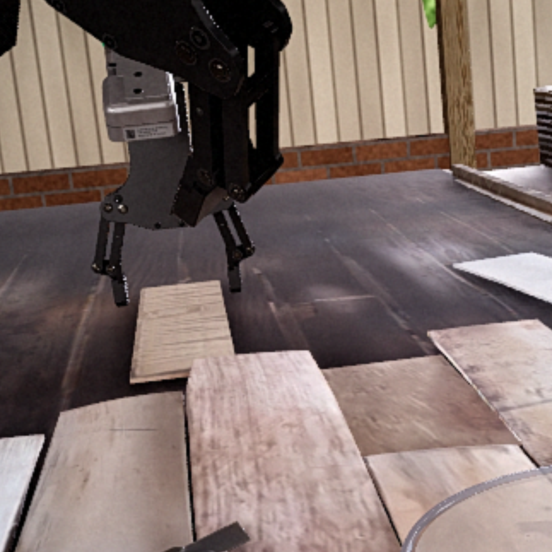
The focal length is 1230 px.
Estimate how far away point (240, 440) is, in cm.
56.9
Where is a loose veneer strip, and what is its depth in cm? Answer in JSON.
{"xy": [161, 354], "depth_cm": 79.1}
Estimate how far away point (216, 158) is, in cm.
33.7
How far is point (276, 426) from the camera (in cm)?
58.3
